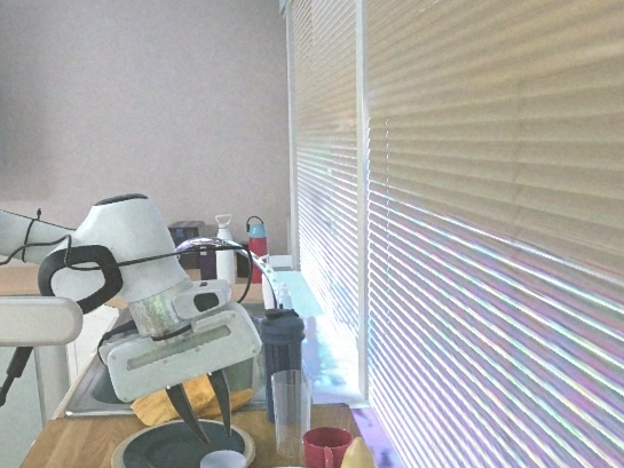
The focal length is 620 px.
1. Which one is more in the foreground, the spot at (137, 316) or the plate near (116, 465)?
the spot at (137, 316)
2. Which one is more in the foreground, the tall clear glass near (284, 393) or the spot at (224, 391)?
the spot at (224, 391)
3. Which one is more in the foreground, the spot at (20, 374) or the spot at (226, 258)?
the spot at (20, 374)
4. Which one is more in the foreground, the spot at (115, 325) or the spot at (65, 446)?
the spot at (65, 446)
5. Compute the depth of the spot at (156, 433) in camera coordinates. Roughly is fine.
116cm
